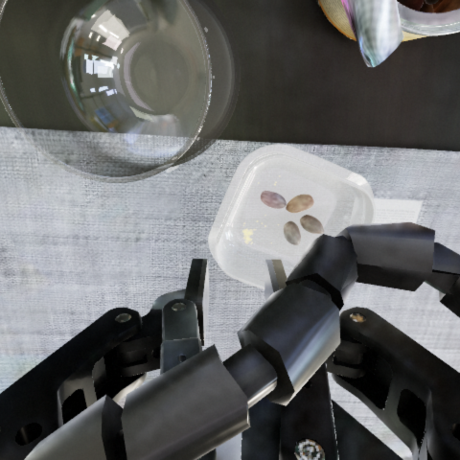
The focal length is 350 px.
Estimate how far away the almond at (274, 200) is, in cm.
23.3
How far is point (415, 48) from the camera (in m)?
0.20
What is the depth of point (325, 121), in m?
0.22
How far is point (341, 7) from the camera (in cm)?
16.9
